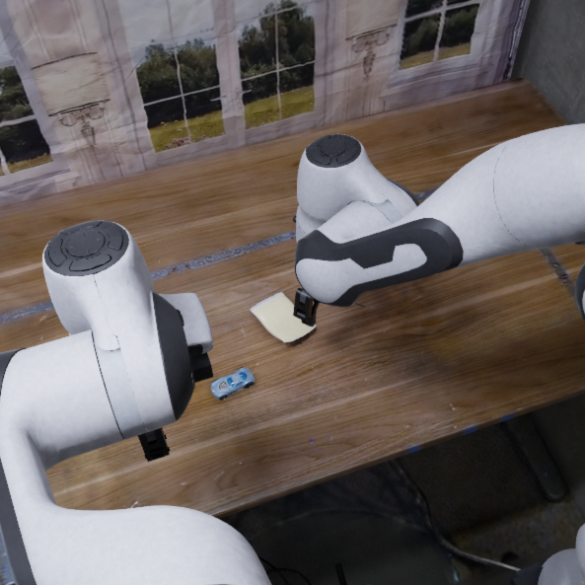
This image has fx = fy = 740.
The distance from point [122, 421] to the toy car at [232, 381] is sixty-five centimetres.
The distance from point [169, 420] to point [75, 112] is ninety-one centimetres.
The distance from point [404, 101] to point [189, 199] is fifty-four centimetres.
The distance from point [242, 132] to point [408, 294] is fifty centimetres.
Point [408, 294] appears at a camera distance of one hundred thirty-five centimetres.
